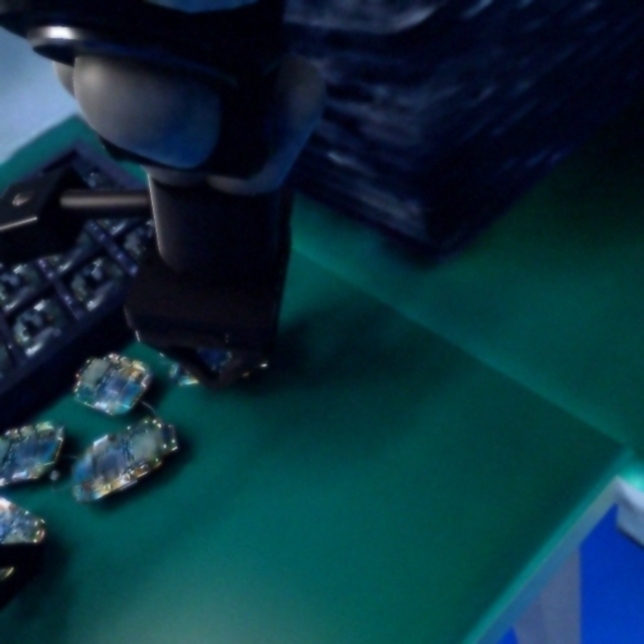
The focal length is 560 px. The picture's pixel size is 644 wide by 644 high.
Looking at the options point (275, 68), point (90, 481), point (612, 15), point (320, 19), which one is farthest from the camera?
point (612, 15)

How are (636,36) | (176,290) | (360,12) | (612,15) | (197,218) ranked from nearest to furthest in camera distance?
1. (197,218)
2. (176,290)
3. (360,12)
4. (612,15)
5. (636,36)

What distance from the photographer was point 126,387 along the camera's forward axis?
0.37m

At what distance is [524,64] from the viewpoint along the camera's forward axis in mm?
322

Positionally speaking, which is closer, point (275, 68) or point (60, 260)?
point (275, 68)

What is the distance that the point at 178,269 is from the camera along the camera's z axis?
0.844ft

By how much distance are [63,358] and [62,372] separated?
11 mm

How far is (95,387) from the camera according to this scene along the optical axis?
0.38 metres

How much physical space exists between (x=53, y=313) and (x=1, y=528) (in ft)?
0.59

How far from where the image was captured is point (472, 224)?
375 mm

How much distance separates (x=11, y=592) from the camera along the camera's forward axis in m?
0.28

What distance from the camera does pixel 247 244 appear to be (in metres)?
0.25

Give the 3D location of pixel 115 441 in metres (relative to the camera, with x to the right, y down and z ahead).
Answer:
(-0.125, 0.072, 0.342)

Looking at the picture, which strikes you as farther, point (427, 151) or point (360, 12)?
point (427, 151)

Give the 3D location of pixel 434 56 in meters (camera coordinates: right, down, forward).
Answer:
(0.057, -0.135, 0.288)

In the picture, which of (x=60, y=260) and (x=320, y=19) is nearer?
(x=320, y=19)

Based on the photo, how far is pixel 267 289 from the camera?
260mm

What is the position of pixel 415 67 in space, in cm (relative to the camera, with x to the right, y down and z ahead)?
(4.7, -12.8, 28.4)

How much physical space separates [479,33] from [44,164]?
523 millimetres

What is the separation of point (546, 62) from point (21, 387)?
0.40m

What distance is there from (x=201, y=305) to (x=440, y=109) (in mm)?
169

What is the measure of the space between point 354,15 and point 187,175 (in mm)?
132

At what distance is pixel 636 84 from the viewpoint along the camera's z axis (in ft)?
1.38
